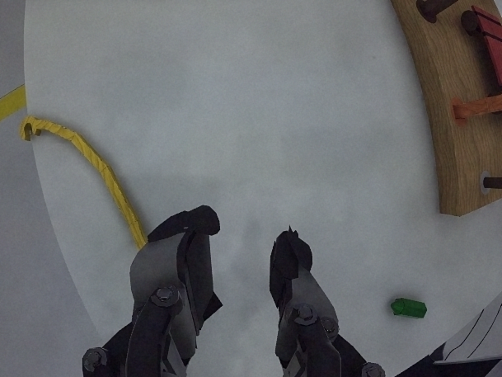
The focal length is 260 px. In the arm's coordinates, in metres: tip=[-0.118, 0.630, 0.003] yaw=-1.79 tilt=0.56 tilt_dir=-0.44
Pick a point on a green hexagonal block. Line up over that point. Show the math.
Green hexagonal block: at (410, 307)
Where the gripper would land: (235, 222)
Error right in the picture: about 0.163 m
Error up in the picture: about -0.077 m
Picture right, in the arm's axes = (cos(yaw), sin(yaw)) = (cos(-1.79), sin(-1.79)) = (-0.217, -0.976)
Picture up, in the arm's axes = (-sin(yaw), cos(yaw)) = (0.976, -0.217)
Move = error right * picture right + error up * picture up = 0.163 * (-0.217, -0.976) + (-0.077) * (0.976, -0.217) = (-0.111, -0.142) m
Goal = tip + move = (-0.118, 0.630) + (-0.111, -0.142) = (-0.229, 0.488) m
Distance to move = sqrt((-0.111)^2 + (-0.142)^2) = 0.180 m
Lined up already (within 0.02 m)? 0.180 >= 0.02, so no
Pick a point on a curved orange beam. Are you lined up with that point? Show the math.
Curved orange beam: at (493, 103)
Where the gripper would land: (235, 222)
Error right in the picture: about 0.191 m
Error up in the picture: about 0.102 m
Picture right, in the arm's axes = (cos(yaw), sin(yaw)) = (cos(-1.79), sin(-1.79)) = (-0.217, -0.976)
Picture up, in the arm's axes = (-sin(yaw), cos(yaw)) = (0.976, -0.217)
Move = error right * picture right + error up * picture up = 0.191 * (-0.217, -0.976) + 0.102 * (0.976, -0.217) = (0.058, -0.209) m
Goal = tip + move = (-0.118, 0.630) + (0.058, -0.209) = (-0.060, 0.421) m
Distance to move = sqrt(0.058^2 + (-0.209)^2) = 0.217 m
Lined up (within 0.02 m)? 0.217 >= 0.02, so no
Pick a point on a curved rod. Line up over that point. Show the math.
Curved rod: at (121, 197)
Where the gripper would land: (235, 222)
Error right in the picture: about -0.080 m
Error up in the picture: about 0.016 m
Picture right, in the arm's axes = (cos(yaw), sin(yaw)) = (cos(-1.79), sin(-1.79)) = (-0.217, -0.976)
Picture up, in the arm's axes = (-sin(yaw), cos(yaw)) = (0.976, -0.217)
Move = error right * picture right + error up * picture up = -0.080 * (-0.217, -0.976) + 0.016 * (0.976, -0.217) = (0.033, 0.075) m
Goal = tip + move = (-0.118, 0.630) + (0.033, 0.075) = (-0.085, 0.705) m
Distance to move = sqrt(0.033^2 + 0.075^2) = 0.082 m
Lined up already (within 0.02 m)? 0.082 >= 0.02, so no
